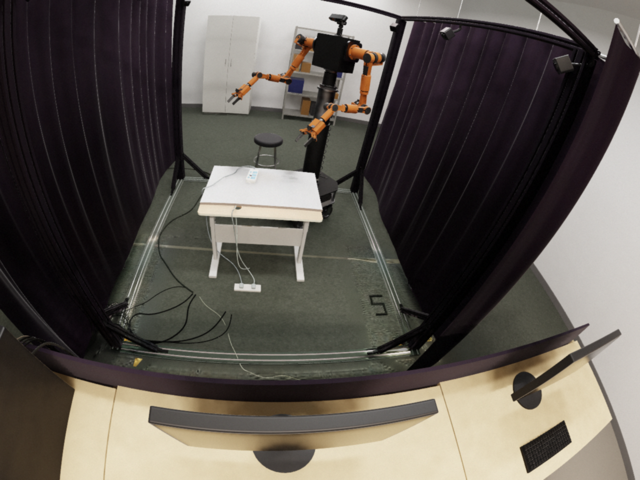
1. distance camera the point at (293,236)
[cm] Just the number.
211
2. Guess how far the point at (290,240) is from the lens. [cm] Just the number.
213
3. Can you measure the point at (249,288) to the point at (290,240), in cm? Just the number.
48
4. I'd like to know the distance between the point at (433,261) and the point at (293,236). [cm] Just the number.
109
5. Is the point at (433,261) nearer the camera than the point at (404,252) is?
yes
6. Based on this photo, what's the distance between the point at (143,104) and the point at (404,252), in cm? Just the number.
278
